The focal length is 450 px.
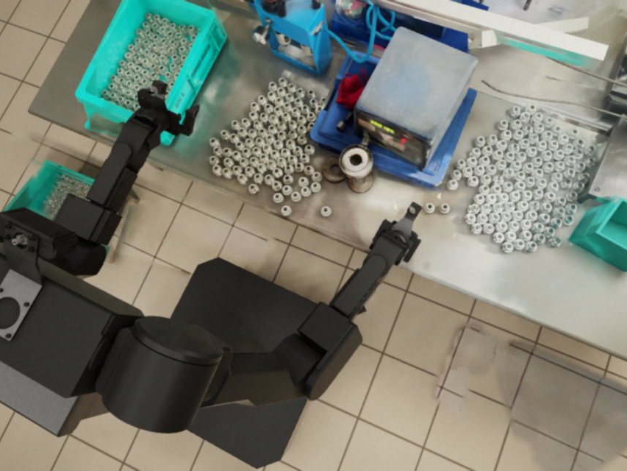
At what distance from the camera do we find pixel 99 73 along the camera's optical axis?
1.348 m

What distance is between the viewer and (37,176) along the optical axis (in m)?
1.994

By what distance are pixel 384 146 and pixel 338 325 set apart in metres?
0.514

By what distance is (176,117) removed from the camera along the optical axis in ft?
3.671

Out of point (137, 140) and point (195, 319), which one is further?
point (195, 319)

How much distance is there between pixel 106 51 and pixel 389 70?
836mm

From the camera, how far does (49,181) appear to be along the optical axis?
205.6cm

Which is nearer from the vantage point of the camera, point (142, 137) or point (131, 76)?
point (142, 137)

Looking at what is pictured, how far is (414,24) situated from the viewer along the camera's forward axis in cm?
128.5

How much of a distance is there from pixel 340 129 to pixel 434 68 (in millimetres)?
283

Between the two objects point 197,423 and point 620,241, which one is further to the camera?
point 197,423

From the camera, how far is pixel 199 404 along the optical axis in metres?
0.595

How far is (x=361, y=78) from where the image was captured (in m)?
1.262

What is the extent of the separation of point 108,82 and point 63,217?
58.6 cm

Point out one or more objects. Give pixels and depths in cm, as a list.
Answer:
- teal crate [608,224]: 115.7 cm

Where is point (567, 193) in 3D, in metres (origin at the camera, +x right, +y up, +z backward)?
(0.671, 0.112, -1.181)

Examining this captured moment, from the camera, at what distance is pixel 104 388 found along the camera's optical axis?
22.87 inches

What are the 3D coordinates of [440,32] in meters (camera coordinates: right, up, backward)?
(0.353, 0.561, -1.249)
